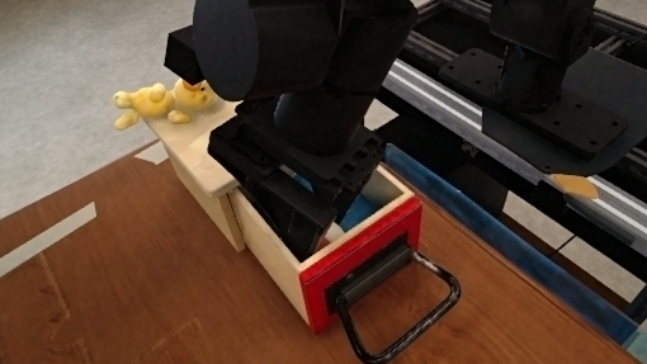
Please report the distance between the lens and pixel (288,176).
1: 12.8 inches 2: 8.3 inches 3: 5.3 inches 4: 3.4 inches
1
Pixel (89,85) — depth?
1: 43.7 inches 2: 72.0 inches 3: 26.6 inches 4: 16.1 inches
2
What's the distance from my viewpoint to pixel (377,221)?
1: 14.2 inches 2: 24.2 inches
1
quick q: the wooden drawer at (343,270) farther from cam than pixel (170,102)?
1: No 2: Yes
1
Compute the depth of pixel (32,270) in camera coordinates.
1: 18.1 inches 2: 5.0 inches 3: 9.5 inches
1
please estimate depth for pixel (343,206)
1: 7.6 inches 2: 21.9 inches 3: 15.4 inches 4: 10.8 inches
3
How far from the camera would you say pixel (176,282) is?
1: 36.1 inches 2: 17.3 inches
2
